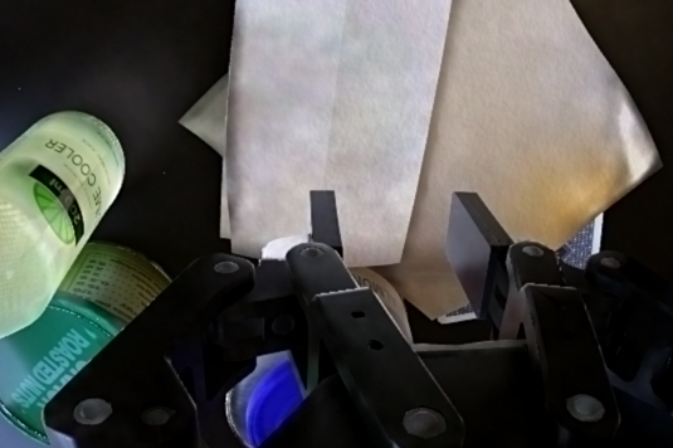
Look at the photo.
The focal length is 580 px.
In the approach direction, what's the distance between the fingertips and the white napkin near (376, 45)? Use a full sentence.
To be level with the white napkin near (376, 45), the gripper must still advance 6.9 cm.

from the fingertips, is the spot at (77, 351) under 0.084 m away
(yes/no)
no

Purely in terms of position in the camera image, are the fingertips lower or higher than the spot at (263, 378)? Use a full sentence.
The fingertips are higher in the camera image.

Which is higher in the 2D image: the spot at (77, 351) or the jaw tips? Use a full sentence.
In the 2D image, the jaw tips appear higher than the spot at (77, 351).

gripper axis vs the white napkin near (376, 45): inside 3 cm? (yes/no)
no

